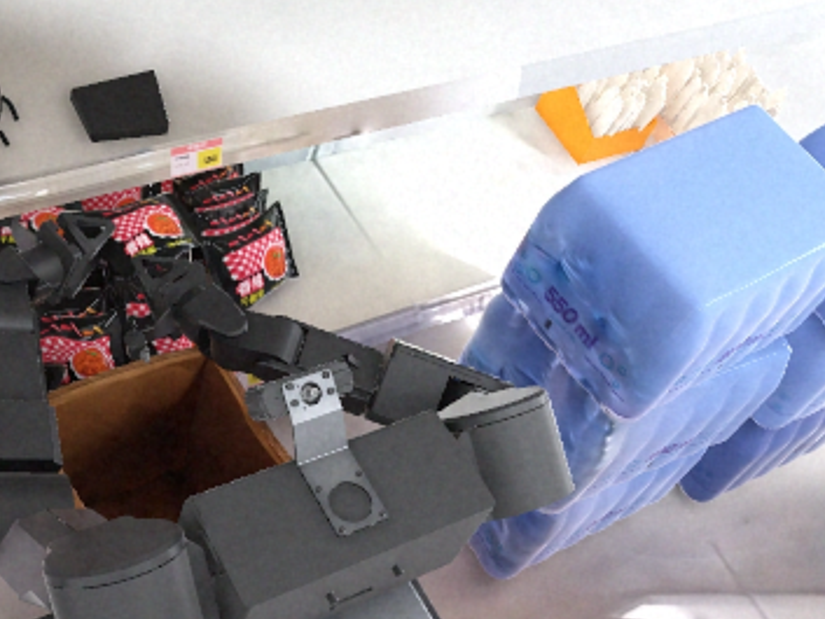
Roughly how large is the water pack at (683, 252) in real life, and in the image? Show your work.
True span ≈ 42.4 cm
Opposite edges: (558, 358), (805, 152)
Apparent span = √((805 − 558)² + (358 − 152)²) = 322 px
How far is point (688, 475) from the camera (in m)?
2.168
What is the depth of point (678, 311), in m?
1.491
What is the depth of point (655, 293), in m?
1.508
